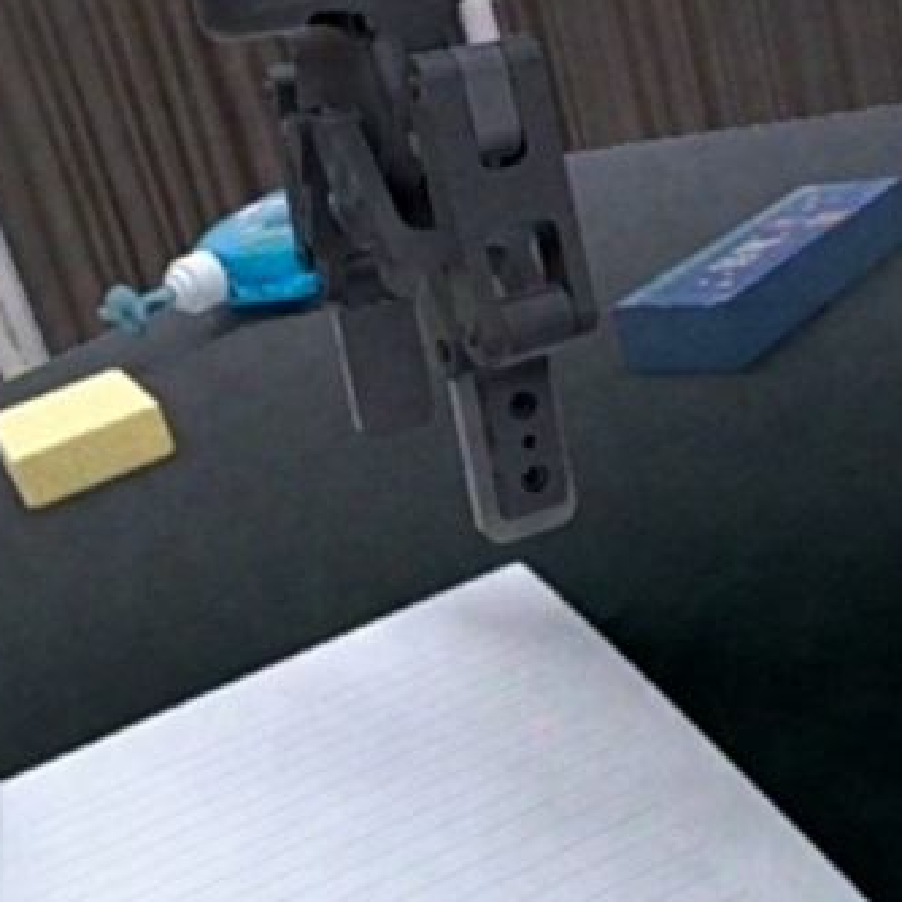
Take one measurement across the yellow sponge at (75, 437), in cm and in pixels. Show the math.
Physical size ≈ 7.0 cm
Edge pixels: (5, 465), (156, 405)
Apparent size = sqrt((156 - 5)^2 + (465 - 405)^2) = 162 px
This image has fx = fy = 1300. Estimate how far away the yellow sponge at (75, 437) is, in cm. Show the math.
Distance = focal length * physical size / apparent size = 1300 * 7.0 / 162 = 56.2 cm
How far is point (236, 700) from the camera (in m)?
0.351
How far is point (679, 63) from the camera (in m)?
1.279
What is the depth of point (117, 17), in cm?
123.5
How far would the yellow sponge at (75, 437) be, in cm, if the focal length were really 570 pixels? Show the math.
Distance = focal length * physical size / apparent size = 570 * 7.0 / 162 = 24.6 cm
